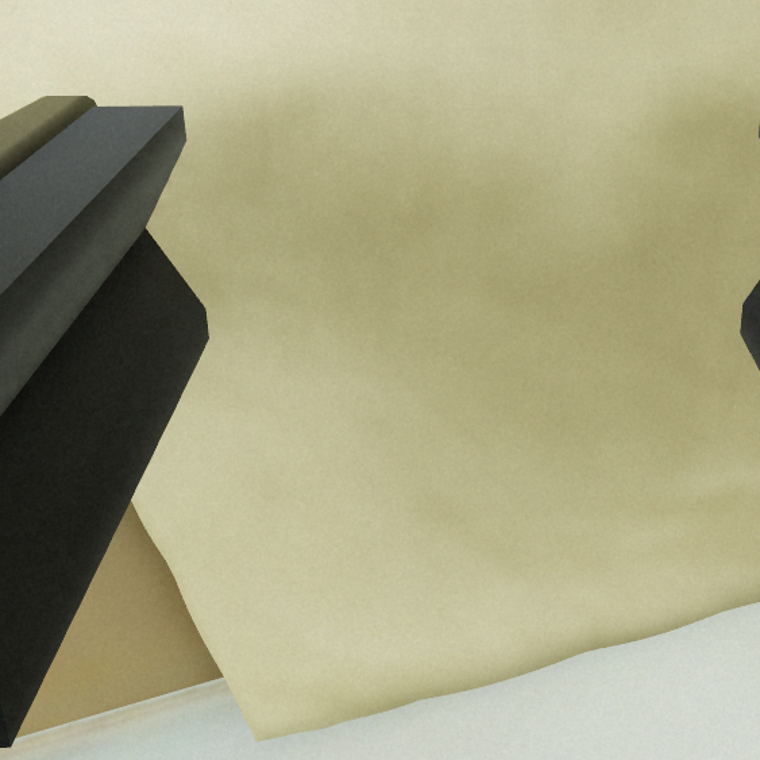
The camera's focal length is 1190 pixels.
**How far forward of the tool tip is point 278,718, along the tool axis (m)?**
0.066 metres

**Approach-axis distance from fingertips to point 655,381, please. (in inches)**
2.5 inches

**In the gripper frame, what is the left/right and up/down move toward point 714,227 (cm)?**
right by 3.6 centimetres, down by 2.3 centimetres

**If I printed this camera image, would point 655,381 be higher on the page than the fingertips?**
no

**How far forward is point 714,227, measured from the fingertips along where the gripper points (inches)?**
2.6 inches

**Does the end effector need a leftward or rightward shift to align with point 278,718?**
left

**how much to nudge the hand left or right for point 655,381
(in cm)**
right by 2.9 centimetres

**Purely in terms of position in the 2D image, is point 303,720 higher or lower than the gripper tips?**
lower

